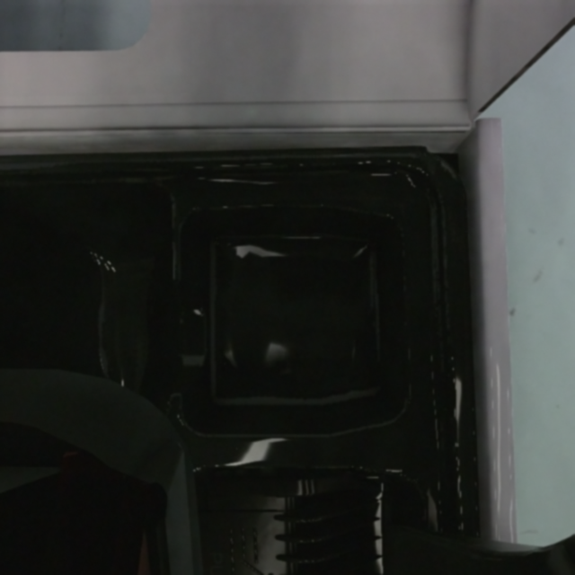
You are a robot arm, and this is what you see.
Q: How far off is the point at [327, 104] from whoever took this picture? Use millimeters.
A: about 103 mm
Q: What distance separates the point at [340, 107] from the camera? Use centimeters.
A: about 10.3 cm
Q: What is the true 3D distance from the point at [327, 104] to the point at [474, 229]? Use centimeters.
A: about 4.3 cm
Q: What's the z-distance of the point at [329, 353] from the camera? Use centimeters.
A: about 12.5 cm
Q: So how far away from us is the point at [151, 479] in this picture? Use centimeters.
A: about 1.6 cm
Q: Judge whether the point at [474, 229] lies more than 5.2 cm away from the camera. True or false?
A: true
